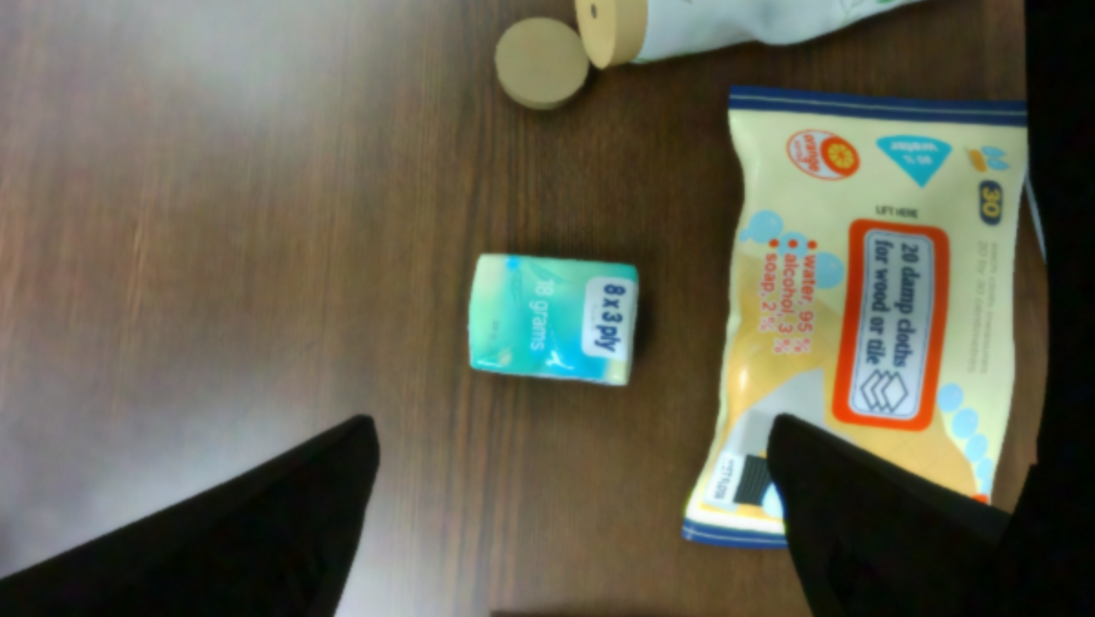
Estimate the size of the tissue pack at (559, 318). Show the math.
Real span ≈ 7.4 cm
Edge pixels: (469, 311), (634, 325)
Span in pixels = √((634 - 469)² + (325 - 311)²) = 166 px
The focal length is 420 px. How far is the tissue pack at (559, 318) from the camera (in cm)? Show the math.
Distance = focal length × real span / span in pixels = 420 × 7.4 / 166 = 18.7 cm
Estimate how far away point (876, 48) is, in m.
0.219
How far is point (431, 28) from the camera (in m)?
0.228
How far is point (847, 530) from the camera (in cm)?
7.3
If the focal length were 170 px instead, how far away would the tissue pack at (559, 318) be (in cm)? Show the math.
Distance = focal length × real span / span in pixels = 170 × 7.4 / 166 = 7.6 cm
